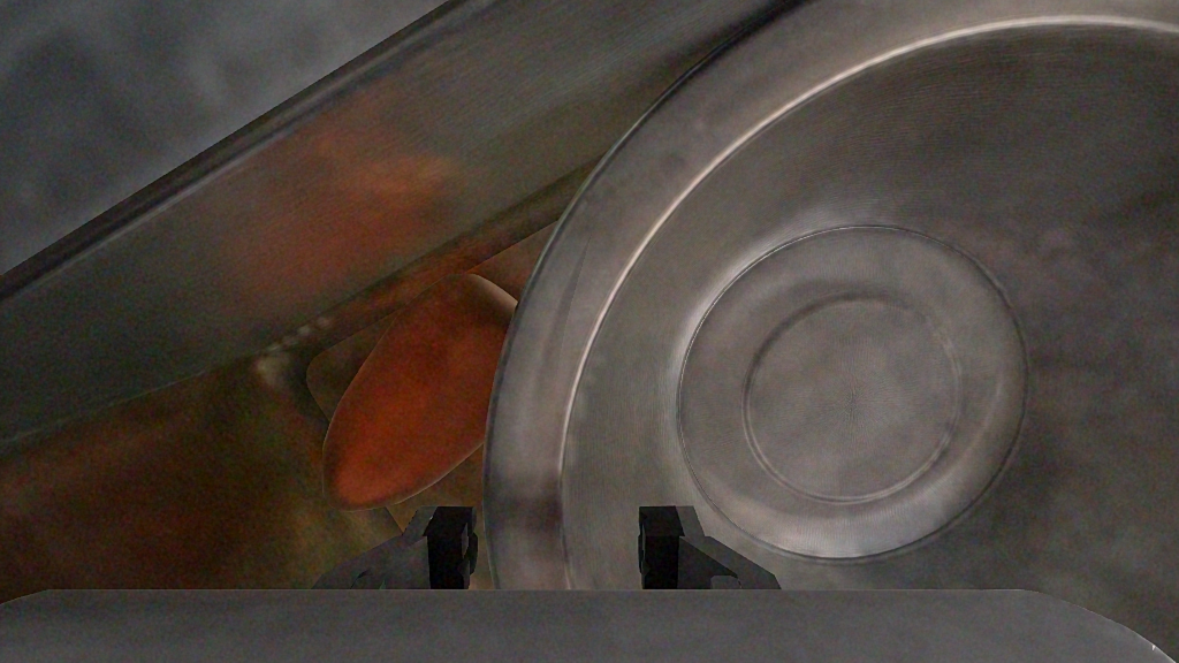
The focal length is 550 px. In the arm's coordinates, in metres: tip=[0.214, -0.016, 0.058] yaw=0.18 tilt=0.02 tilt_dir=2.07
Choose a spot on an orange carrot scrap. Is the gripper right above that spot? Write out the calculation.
Orange carrot scrap: pixel (389, 413)
Spot straight below the gripper: (560, 508)
Offset right in the picture ≈ -0.066 m
Offset up in the picture ≈ 0.012 m
Picture right, in the arm's axes = (cos(yaw), sin(yaw)) = (cos(0.18), sin(0.18)) = (0.984, 0.179)
Picture up, in the arm's axes = (-sin(yaw), cos(yaw)) = (-0.179, 0.984)
Move = offset right × picture right + offset up × picture up = -0.066 × (0.984, 0.179) + 0.012 × (-0.179, 0.984) = (-0.067, 0.000) m
Goal = tip + move = (0.214, -0.016) + (-0.067, 0.000) = (0.147, -0.016) m
Distance to move = √((-0.067)² + 0.000²) = 0.067 m
Lined up (within 0.02 m)? 0.067 ≥ 0.02, so no
